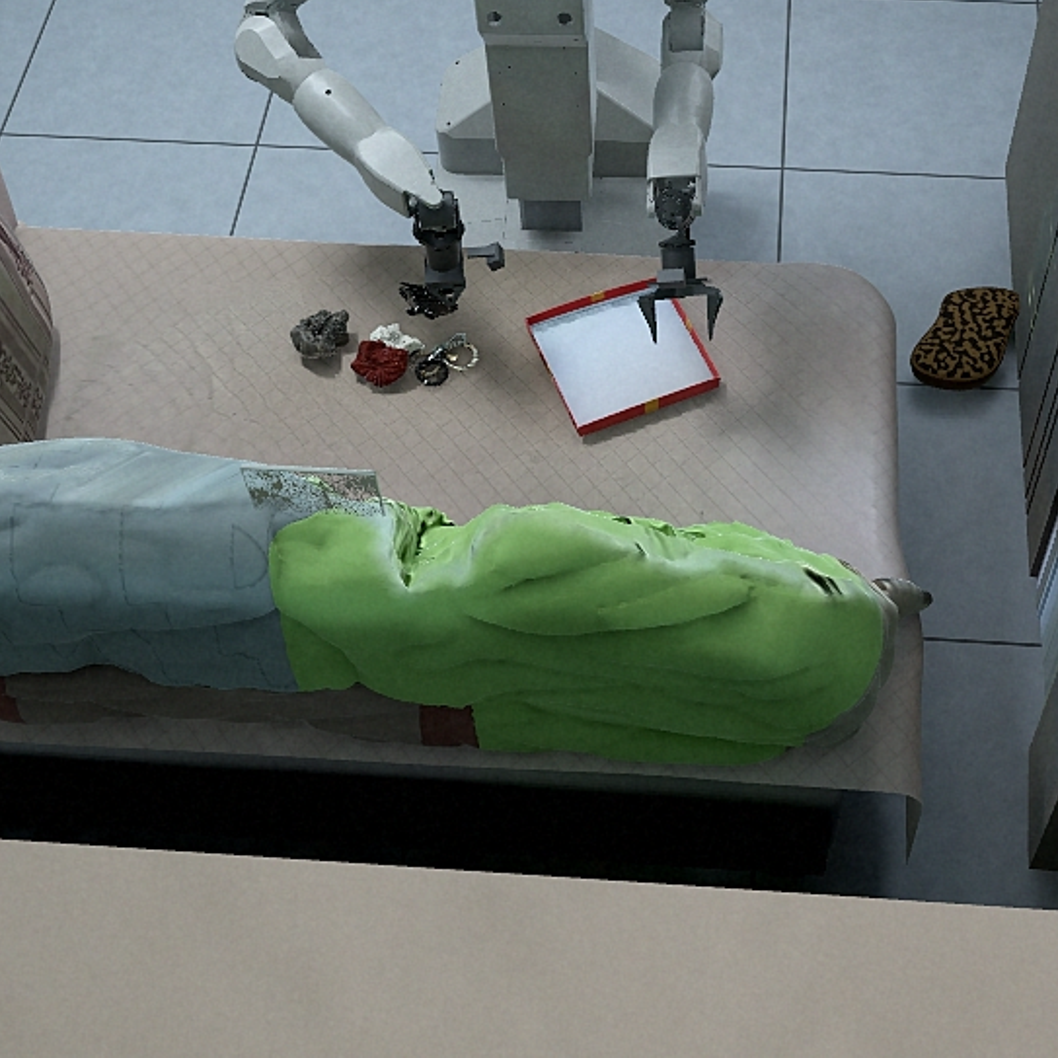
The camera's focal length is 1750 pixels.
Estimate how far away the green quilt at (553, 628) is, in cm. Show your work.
Physical span ≈ 83.6 cm
Opposite edges: (276, 607), (880, 654)
Apparent span = √((880 - 276)² + (654 - 607)²) = 606 px
Distance from the camera = focal length × physical span / apparent span = 1750 × 83.6 / 606 = 241.4 cm
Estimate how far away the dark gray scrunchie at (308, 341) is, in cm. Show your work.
Physical span ≈ 9.8 cm
Opposite edges: (290, 336), (346, 332)
Apparent span = √((346 - 290)² + (336 - 332)²) = 56 px
Distance from the camera = focal length × physical span / apparent span = 1750 × 9.8 / 56 = 306.2 cm
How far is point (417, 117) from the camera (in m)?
4.05
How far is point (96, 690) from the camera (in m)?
2.58
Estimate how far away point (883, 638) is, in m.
2.55
